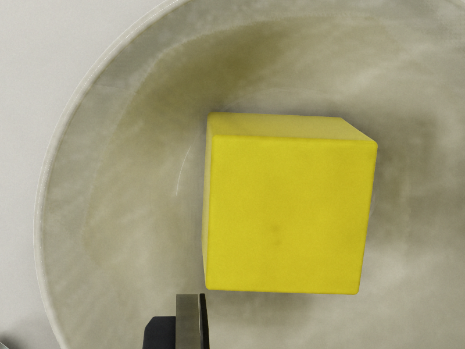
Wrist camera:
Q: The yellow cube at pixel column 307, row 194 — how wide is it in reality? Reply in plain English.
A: Width-wise, the yellow cube at pixel column 307, row 194 comes in at 2.0 inches.
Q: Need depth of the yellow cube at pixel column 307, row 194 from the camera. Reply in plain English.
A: The scene depth at the yellow cube at pixel column 307, row 194 is 8.2 inches.
